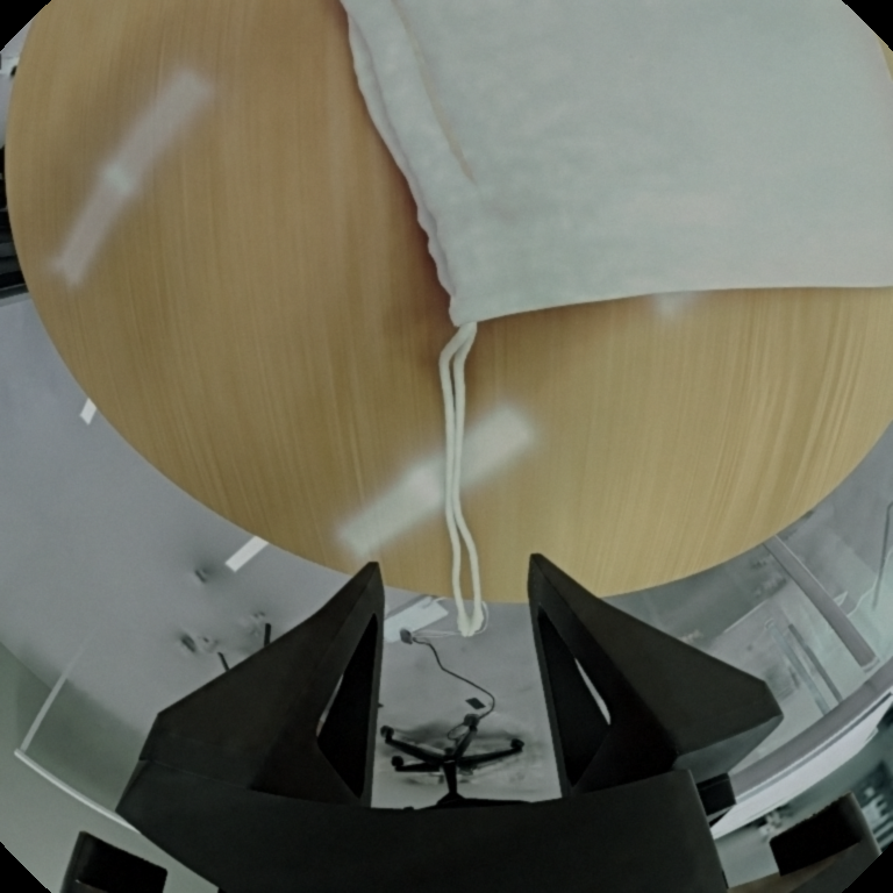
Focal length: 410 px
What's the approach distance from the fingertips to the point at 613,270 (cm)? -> 4.4 centimeters
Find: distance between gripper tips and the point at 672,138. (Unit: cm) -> 16.1 centimeters
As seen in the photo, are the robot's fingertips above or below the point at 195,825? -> above
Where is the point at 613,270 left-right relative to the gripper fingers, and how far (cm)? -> right 5.3 centimeters
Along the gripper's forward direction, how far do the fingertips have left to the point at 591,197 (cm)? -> 4.4 centimeters
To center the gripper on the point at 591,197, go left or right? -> right
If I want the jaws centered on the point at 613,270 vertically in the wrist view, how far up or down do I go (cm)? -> up 8.3 centimeters
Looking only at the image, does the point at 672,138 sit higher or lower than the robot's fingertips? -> higher
